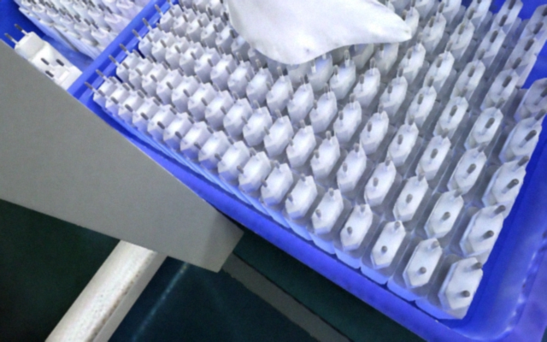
Seen from the camera, pixel (532, 242) lies at a depth of two hundred fourteen millimetres.
The range from the camera to pixel (313, 249) is two hundred twenty-seven millimetres.
The camera's distance to pixel (329, 114) comes out to two hundred eighty millimetres.
The estimated depth of pixel (119, 104) from the camera is three hundred twenty-nine millimetres.
Pixel (385, 190) lies at roughly two hundred thirty-two millimetres from the camera.
distance from pixel (62, 269) to pixel (532, 242) is roughly four hundred sixty millimetres
